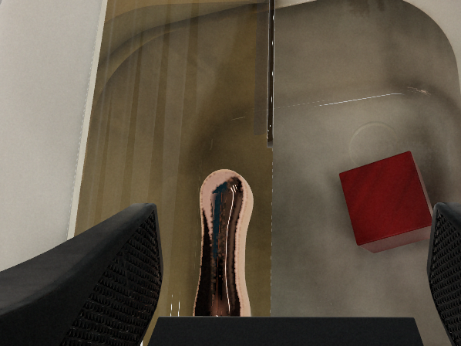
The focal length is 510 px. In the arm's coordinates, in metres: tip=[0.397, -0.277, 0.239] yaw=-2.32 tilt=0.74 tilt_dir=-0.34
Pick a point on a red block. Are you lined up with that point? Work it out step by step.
Red block: at (382, 195)
Where the gripper would land if lowered straight down: (416, 284)
Error right in the picture: about -0.011 m
Error up in the picture: about 0.051 m
Picture right, in the arm's axes = (cos(yaw), sin(yaw)) = (cos(-2.32), sin(-2.32)) = (-0.681, -0.732)
Picture up, in the arm's axes = (-sin(yaw), cos(yaw)) = (0.732, -0.681)
Move = error right * picture right + error up * picture up = -0.011 * (-0.681, -0.732) + 0.051 * (0.732, -0.681) = (0.045, -0.027) m
New position = tip + move = (0.397, -0.277) + (0.045, -0.027) = (0.442, -0.304) m
Length of the move = sqrt(0.045^2 + (-0.027)^2) = 0.052 m
Lined up (within 0.02 m)? 0.052 >= 0.02, so no
